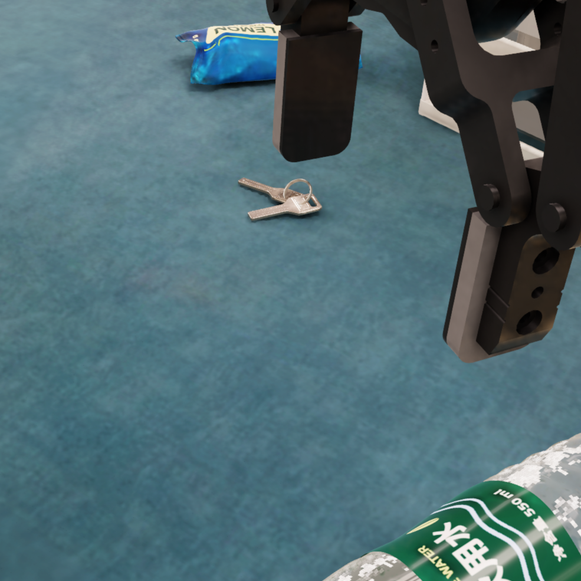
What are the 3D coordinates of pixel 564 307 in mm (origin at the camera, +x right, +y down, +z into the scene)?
(143, 9, 515)

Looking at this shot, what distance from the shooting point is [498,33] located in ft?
0.656

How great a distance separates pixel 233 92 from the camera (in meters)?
0.690

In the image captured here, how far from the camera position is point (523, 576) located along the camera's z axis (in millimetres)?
306

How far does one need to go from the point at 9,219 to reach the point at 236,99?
20.0cm

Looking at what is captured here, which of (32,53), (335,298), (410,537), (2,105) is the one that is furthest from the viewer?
(32,53)

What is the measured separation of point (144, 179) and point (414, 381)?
22.3 centimetres

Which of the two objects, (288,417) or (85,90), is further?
(85,90)

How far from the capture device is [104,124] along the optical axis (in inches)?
25.29

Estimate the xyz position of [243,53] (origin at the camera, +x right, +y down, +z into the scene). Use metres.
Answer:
(-0.033, -0.165, 0.691)

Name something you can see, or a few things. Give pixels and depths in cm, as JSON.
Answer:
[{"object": "blue cookie packet", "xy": [235, 59], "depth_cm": 68.8}, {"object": "silver keys", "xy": [291, 197], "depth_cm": 57.4}]

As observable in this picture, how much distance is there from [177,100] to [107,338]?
0.832ft

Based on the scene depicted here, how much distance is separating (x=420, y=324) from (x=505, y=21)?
0.310 metres

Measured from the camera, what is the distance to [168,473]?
408 mm

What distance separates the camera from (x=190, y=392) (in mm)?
448

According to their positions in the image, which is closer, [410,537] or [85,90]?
[410,537]

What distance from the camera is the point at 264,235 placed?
55.2cm

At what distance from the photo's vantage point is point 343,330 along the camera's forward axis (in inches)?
19.28
